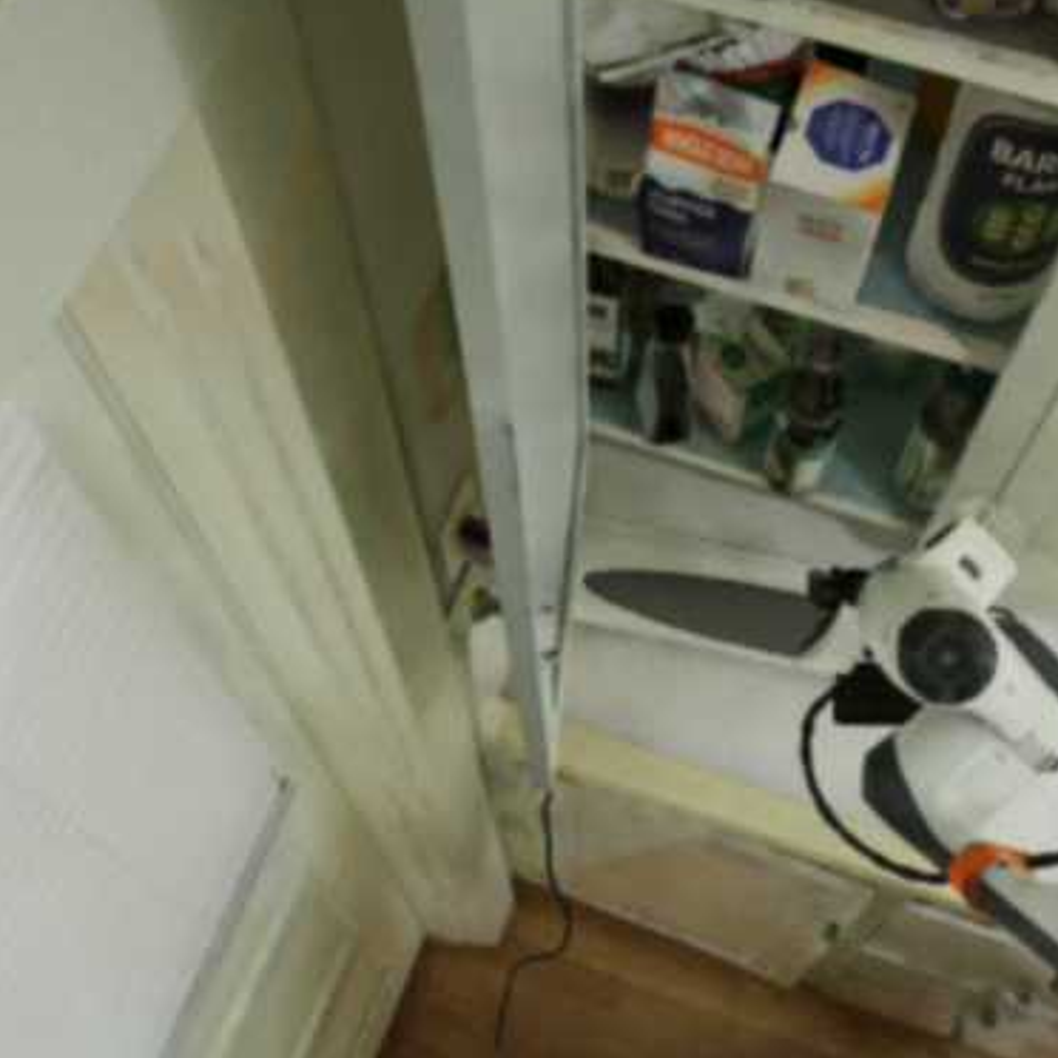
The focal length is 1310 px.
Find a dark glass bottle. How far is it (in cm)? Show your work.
Location: (809, 385)
Edge pixels: (777, 408), (841, 424)
Apparent span = √((841 - 777)² + (424 - 408)²) = 66 px
Physical span ≈ 6.5 cm
Depth = focal length · physical span / apparent span = 1310 · 6.5 / 66 = 129.0 cm
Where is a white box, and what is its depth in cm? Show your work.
Location: (843, 155)
Edge pixels: (793, 295), (863, 77)
Apparent span = √((863 - 793)² + (295 - 77)²) = 229 px
Physical span ≈ 18.3 cm
Depth = focal length · physical span / apparent span = 1310 · 18.3 / 229 = 104.7 cm
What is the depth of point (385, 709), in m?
1.29
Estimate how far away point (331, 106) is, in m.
0.75
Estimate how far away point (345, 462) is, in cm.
89.8
